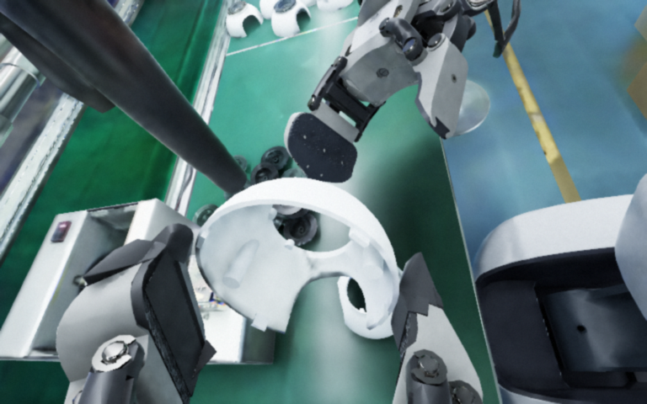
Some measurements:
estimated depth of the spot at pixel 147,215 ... 251 millimeters.
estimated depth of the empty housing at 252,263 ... 143 millimeters.
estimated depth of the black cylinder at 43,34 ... 142 millimeters.
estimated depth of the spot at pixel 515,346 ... 764 millimeters.
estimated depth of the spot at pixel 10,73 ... 274 millimeters.
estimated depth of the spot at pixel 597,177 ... 1116 millimeters.
